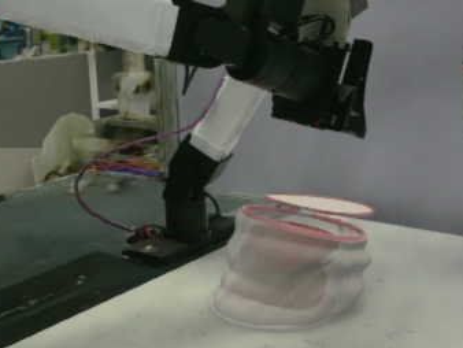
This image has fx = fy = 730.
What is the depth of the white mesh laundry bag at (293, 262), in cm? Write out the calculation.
Physical span ≈ 15.6 cm
Endpoints: (226, 255), (362, 270)
Span in the image = √((362 - 226)² + (270 - 255)²) = 137 px
Distance = focal length × physical span / span in the image = 730 × 15.6 / 137 = 83.1 cm
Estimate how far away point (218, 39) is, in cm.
68.0
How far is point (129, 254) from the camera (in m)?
1.03
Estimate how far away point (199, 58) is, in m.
0.68
